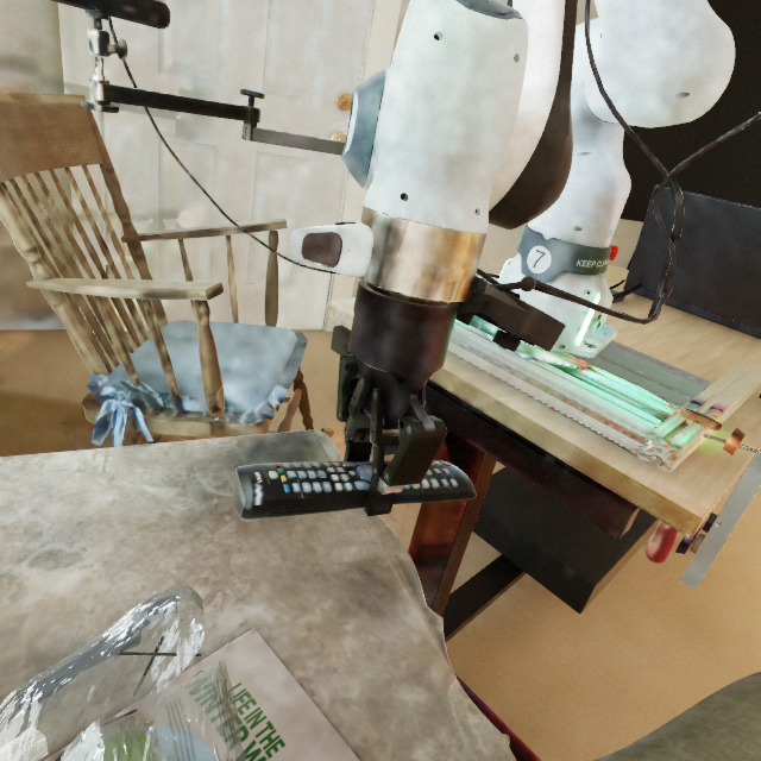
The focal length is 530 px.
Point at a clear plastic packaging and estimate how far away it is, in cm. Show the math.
Position in the image: (126, 668)
Endpoints: (79, 648), (122, 709)
Size in the image = sqrt((122 - 79)^2 + (709 - 648)^2) = 75 px
True size: about 5.7 cm
Depth = focal length * true size / size in the image = 530 * 5.7 / 75 = 40.3 cm
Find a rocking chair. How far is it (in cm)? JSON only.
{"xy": [60, 123], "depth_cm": 116.9}
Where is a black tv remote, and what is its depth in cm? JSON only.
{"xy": [304, 494], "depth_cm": 39.7}
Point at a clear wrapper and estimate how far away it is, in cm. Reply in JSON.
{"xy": [181, 724], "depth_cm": 38.5}
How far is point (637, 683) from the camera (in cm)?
117.4
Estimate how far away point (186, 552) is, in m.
0.575
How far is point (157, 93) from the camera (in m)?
0.740
